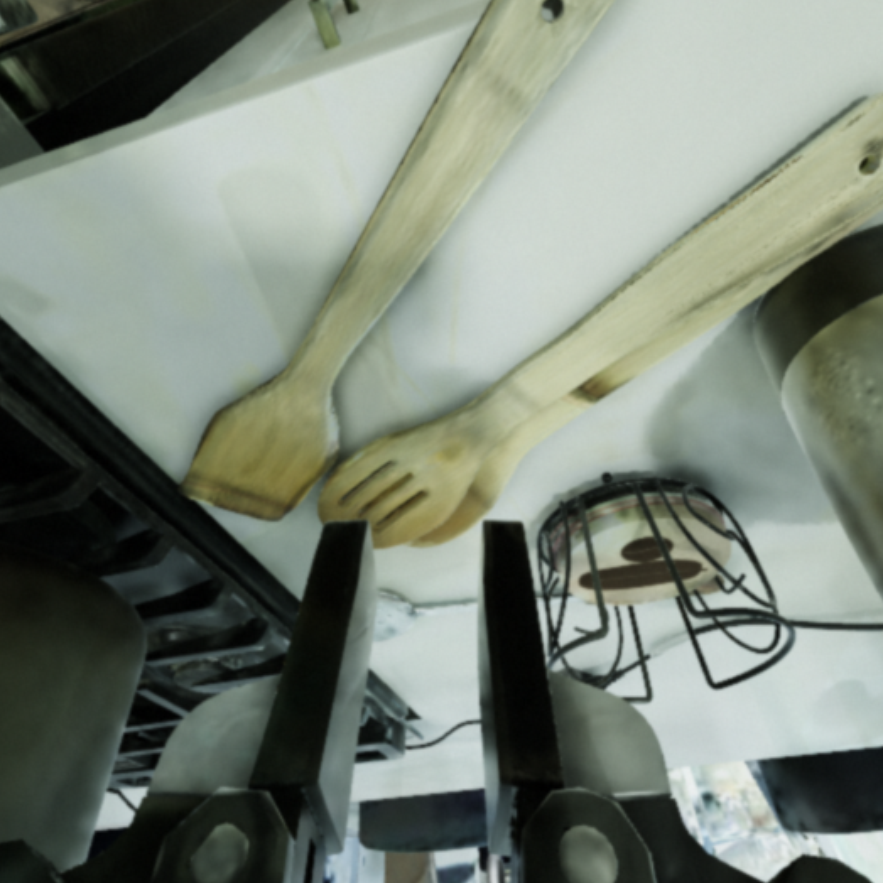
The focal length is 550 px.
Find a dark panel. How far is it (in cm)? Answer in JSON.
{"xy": [48, 78], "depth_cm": 29.4}
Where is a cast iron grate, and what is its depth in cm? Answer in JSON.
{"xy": [71, 487], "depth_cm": 25.7}
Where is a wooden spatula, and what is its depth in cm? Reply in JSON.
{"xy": [495, 78], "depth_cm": 16.3}
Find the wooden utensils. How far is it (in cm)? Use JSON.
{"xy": [787, 228], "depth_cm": 19.2}
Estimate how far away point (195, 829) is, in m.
0.051
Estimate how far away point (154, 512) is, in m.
0.306
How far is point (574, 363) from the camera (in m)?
0.237
